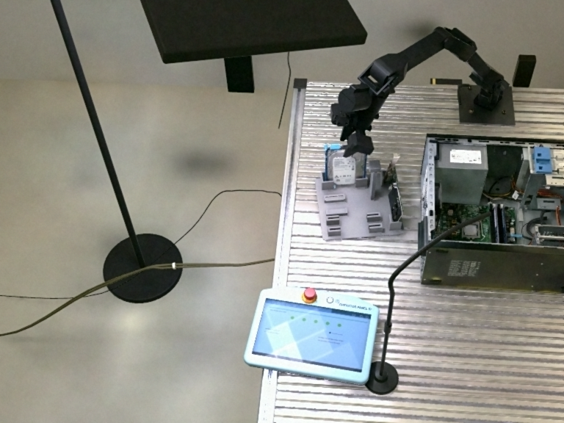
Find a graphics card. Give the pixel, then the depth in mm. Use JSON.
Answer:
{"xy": [390, 174], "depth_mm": 2225}

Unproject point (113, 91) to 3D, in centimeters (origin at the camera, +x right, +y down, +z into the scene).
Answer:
(-74.9, -53.4, 365.1)

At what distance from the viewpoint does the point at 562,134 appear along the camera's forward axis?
93.57 inches

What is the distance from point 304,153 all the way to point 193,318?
90.5 cm

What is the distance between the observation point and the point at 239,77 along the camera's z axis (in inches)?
139.35

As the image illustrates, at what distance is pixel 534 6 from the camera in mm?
3131

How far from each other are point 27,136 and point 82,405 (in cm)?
128.3

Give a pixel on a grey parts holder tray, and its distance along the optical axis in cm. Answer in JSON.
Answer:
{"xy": [366, 205], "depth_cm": 223.1}

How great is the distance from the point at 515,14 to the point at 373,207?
4.499 ft

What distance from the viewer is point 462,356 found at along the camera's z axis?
6.499ft

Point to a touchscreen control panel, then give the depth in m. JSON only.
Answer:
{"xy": [338, 354], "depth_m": 1.949}

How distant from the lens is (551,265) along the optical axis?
1959 millimetres

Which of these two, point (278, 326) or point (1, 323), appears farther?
point (1, 323)

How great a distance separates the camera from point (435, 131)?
2.387 m

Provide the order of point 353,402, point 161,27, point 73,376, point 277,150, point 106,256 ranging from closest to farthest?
point 161,27, point 353,402, point 73,376, point 106,256, point 277,150

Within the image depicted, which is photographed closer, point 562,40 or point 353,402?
point 353,402

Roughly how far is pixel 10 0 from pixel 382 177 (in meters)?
1.926

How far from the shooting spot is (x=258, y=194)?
328.3 centimetres

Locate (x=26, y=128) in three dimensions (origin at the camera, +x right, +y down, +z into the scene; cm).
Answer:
(-110.2, -35.6, 353.8)

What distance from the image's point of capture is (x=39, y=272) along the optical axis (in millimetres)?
3105
